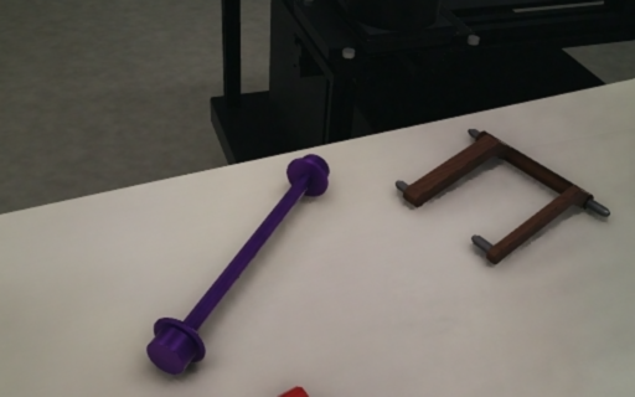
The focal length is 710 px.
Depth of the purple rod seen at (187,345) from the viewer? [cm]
32.1 centimetres
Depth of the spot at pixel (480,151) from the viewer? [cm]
45.8 centimetres
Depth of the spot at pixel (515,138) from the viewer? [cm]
51.1 centimetres
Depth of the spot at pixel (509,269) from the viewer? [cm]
40.2 centimetres
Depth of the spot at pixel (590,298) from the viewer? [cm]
38.9 centimetres
